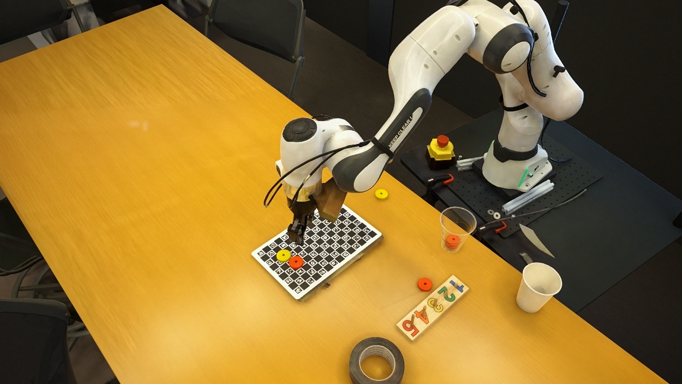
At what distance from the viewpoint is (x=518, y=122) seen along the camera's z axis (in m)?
1.324

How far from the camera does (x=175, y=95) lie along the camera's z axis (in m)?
1.761

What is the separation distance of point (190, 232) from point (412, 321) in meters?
0.653

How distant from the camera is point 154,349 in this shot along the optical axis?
1112 mm

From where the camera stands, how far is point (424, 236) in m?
1.343

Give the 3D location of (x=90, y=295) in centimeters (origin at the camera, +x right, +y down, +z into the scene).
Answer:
(-62.8, 26.0, 120.4)

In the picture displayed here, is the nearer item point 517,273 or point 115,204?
point 517,273

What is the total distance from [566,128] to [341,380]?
4.030 ft

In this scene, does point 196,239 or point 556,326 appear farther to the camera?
point 196,239

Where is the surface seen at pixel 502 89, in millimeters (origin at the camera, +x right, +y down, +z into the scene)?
(444, -280, 1321)

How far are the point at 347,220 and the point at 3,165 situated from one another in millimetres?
1100

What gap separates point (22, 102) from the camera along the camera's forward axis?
1.725 meters

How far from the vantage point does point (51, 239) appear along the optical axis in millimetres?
1320

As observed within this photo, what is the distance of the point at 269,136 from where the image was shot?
63.67 inches

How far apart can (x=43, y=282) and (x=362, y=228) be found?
6.163 feet

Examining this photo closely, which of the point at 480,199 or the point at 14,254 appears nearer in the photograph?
the point at 480,199

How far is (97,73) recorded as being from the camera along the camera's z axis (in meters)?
1.851
